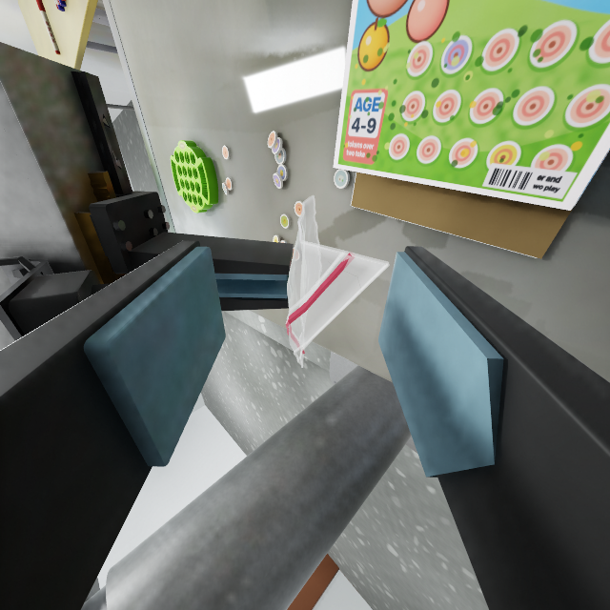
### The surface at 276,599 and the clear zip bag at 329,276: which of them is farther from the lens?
the surface at 276,599

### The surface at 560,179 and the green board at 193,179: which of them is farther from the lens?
the green board at 193,179

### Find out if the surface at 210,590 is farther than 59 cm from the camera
no

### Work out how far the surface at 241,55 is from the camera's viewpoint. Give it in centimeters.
28.5 cm

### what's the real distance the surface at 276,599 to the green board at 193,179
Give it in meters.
0.565 m

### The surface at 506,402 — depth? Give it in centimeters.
3.1 cm

